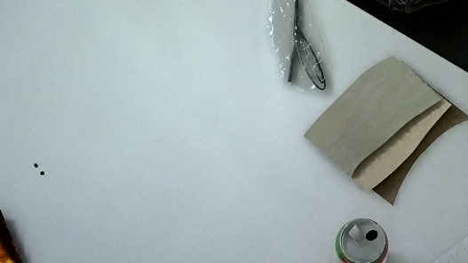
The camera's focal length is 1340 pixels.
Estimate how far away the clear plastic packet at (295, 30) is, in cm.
188.7
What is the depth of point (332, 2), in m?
1.866
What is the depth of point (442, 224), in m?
1.753
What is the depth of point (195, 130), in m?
1.790
